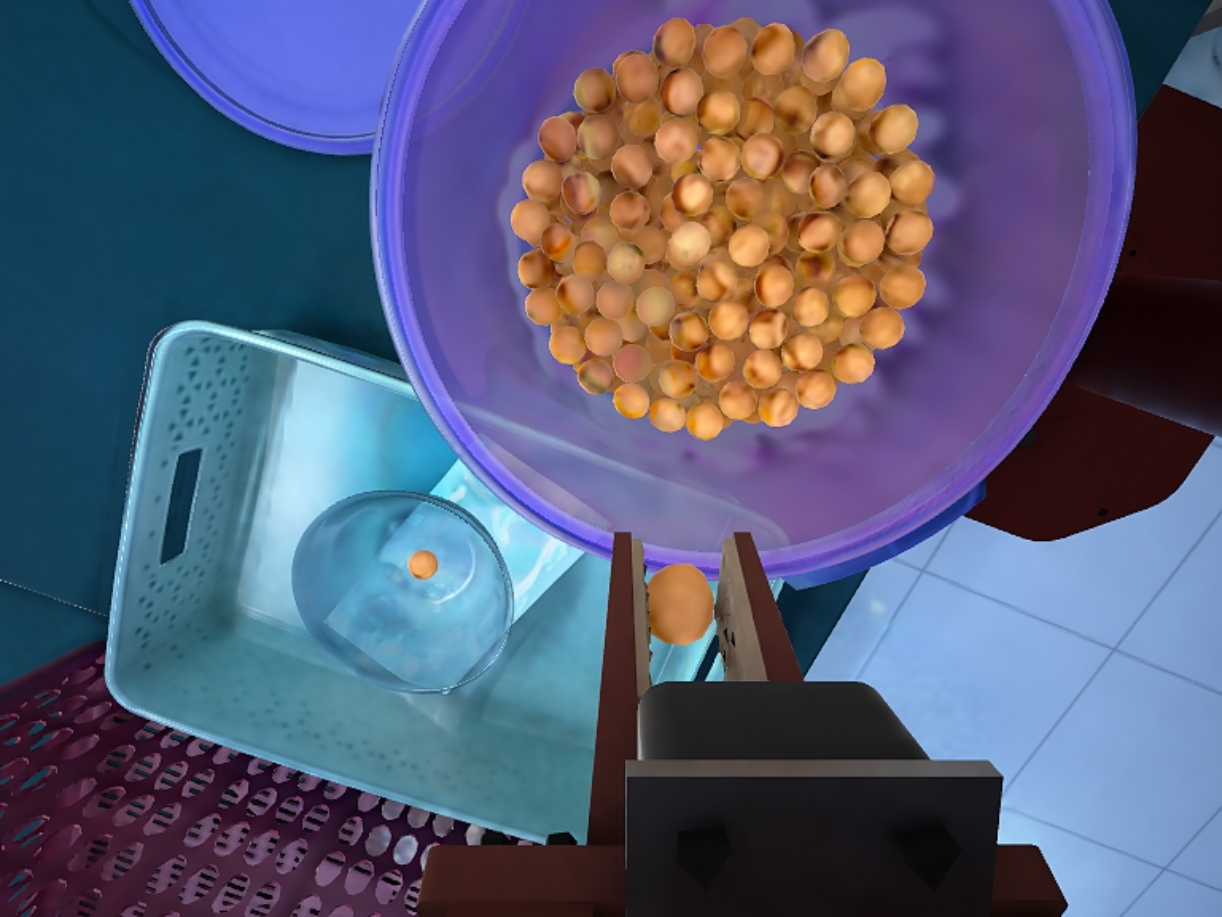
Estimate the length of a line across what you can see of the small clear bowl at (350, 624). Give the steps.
Real span ≈ 12.2 cm
Opposite edges: (292, 592), (513, 592)
Span in pixels = 513 − 292 = 221 px
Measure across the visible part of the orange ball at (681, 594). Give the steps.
Real span ≈ 1.7 cm
Opposite edges: (681, 563), (681, 644)
Span in pixels = 644 − 563 = 81 px
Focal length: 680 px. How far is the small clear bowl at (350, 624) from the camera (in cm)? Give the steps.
Depth = focal length × real span / span in pixels = 680 × 12.2 / 221 = 37.5 cm
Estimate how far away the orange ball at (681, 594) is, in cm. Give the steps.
Depth = focal length × real span / span in pixels = 680 × 1.7 / 81 = 14.3 cm
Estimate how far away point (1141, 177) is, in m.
0.823
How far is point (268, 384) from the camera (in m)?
0.395
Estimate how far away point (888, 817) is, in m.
0.049
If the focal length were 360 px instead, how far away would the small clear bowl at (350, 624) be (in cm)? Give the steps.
Depth = focal length × real span / span in pixels = 360 × 12.2 / 221 = 19.9 cm
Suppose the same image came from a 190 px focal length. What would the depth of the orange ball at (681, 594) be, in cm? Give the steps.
Depth = focal length × real span / span in pixels = 190 × 1.7 / 81 = 4.0 cm
